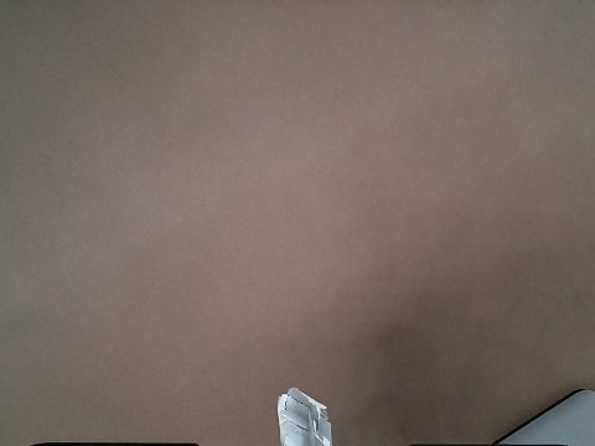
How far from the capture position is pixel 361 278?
296 millimetres

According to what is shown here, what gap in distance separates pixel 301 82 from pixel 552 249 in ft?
0.676

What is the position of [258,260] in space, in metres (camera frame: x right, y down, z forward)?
(-0.025, 0.024, 0.292)

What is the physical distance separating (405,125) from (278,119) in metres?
0.086

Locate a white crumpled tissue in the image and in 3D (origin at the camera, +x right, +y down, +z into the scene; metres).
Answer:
(295, 414), at (0.000, 0.061, 0.144)

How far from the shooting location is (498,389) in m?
0.300

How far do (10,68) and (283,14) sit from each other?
17.2cm

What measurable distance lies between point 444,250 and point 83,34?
10.62 inches

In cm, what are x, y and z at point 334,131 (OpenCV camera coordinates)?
(2.4, -6.0, 29.9)

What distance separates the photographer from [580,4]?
1.032 ft

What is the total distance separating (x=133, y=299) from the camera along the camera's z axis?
0.938ft

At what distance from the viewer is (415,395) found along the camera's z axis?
0.296m

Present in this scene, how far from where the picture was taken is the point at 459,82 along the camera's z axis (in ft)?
1.004

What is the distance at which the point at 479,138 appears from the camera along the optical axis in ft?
1.002

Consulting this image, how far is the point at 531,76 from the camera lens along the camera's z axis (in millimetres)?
310
